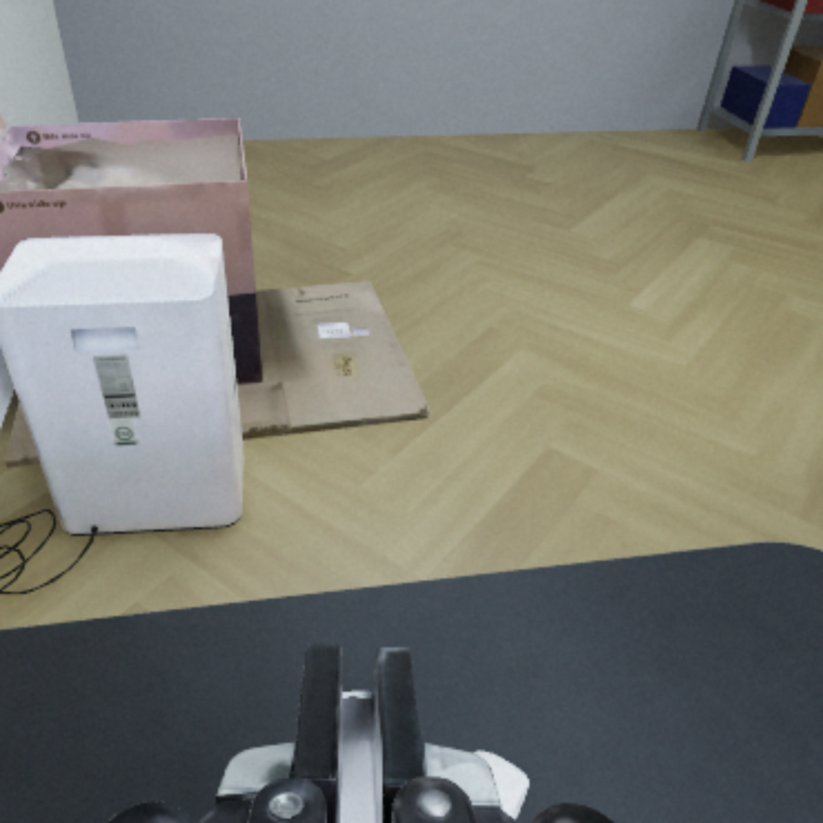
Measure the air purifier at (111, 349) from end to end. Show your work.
Actual size ≈ 54.5 cm
Opposite edges: (100, 236), (131, 533)
Apparent size = √((131 - 100)² + (533 - 236)²) = 299 px
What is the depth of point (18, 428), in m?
1.62
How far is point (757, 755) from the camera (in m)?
0.31
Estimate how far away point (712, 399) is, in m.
1.76
